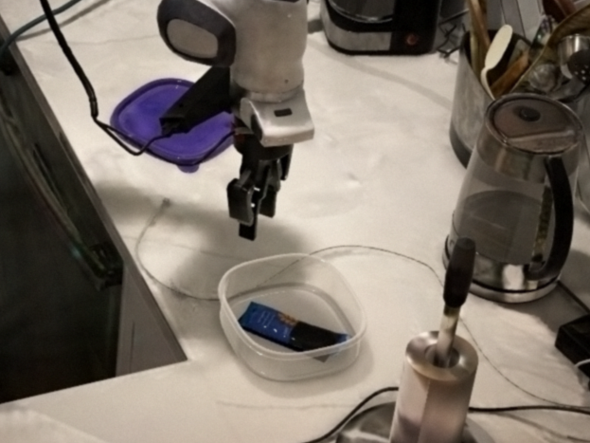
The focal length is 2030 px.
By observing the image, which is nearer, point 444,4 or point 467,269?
point 467,269

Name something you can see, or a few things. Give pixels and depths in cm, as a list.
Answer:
- paper towel holder (461, 269): 218.2 cm
- thin cable (136, 248): 264.0 cm
- clear plastic container (266, 285): 260.2 cm
- glass electric kettle (526, 146): 250.6 cm

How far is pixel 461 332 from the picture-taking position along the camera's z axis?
258.4 cm

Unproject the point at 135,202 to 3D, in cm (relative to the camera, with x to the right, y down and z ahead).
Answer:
(-21.2, -2.5, 271.4)

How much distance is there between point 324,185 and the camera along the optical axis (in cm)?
278.6

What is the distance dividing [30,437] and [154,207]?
0.457 metres

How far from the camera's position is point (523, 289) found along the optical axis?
2629mm

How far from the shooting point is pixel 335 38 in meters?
3.023

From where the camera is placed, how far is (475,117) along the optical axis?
2.777 m

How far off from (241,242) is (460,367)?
1.634ft

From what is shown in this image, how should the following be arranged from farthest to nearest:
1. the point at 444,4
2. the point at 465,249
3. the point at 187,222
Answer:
the point at 444,4 → the point at 187,222 → the point at 465,249

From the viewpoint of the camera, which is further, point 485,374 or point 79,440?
point 485,374

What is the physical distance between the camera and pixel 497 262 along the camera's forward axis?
2596 mm

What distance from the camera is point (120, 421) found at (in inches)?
94.42

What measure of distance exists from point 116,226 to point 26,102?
0.465 m

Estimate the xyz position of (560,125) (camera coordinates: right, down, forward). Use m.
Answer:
(0.332, -0.120, 2.546)

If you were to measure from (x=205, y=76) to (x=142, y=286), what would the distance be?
0.968ft

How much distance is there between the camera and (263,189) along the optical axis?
8.164 feet
